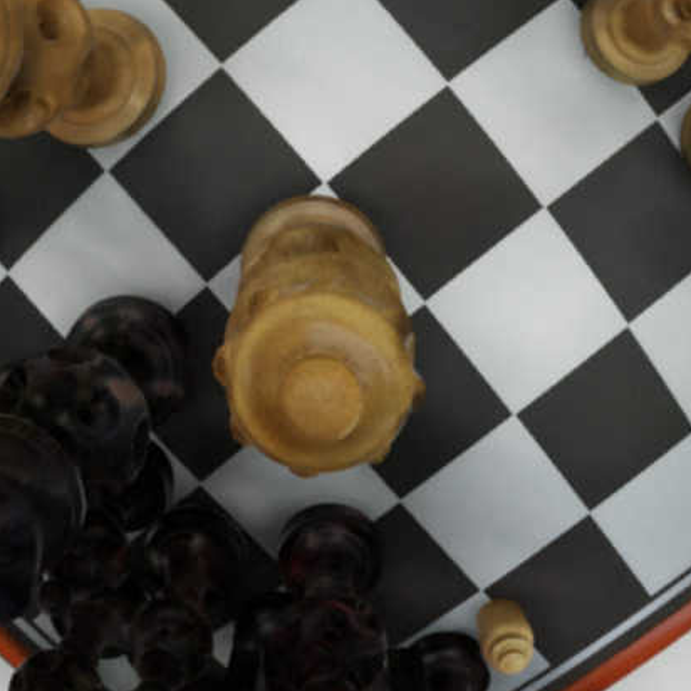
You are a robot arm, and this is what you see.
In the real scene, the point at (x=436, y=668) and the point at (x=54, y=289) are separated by 15.1 cm, point to point.
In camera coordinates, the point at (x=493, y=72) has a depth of 17.4 cm.
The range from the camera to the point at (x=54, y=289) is 18.7 cm.
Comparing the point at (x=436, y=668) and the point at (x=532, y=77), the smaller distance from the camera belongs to the point at (x=532, y=77).
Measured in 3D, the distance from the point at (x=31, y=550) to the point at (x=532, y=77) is 15.3 cm.
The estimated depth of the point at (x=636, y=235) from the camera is 18.4 cm.
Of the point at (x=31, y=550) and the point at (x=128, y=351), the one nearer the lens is the point at (x=31, y=550).
